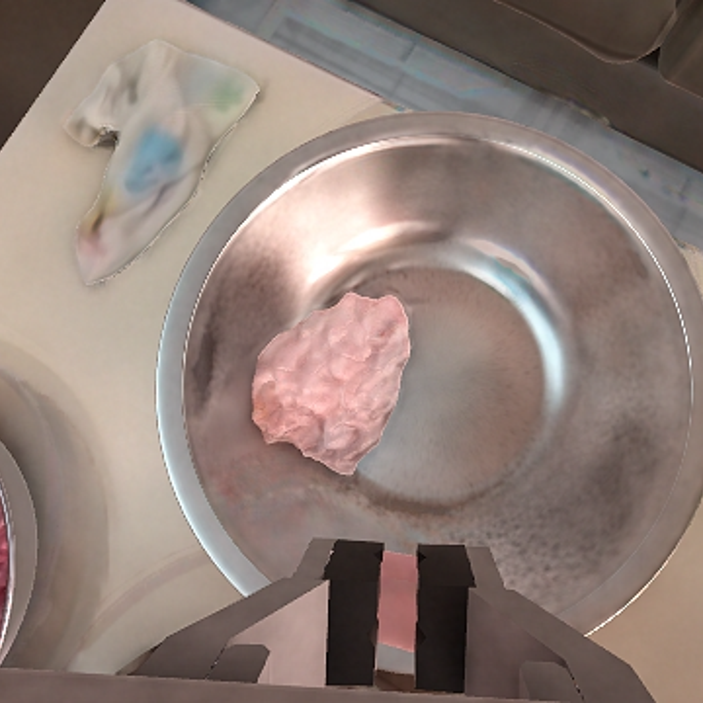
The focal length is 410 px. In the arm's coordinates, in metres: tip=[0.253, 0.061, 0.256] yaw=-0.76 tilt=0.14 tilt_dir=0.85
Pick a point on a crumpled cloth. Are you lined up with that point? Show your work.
Crumpled cloth: pixel (202, 98)
Where the gripper would land: (407, 457)
Offset right in the picture ≈ -0.166 m
Offset up in the picture ≈ 0.256 m
Picture right, in the arm's axes = (cos(yaw), sin(yaw)) = (cos(-0.76), sin(-0.76)) = (0.725, -0.689)
Picture up, in the arm's axes = (-sin(yaw), cos(yaw)) = (0.689, 0.725)
Move = offset right × picture right + offset up × picture up = -0.166 × (0.725, -0.689) + 0.256 × (0.689, 0.725) = (0.056, 0.300) m
Goal = tip + move = (0.253, 0.061) + (0.056, 0.300) = (0.309, 0.361) m
Length of the move = √(0.056² + 0.300²) = 0.305 m
Lined up (within 0.02 m)? 0.305 ≥ 0.02, so no
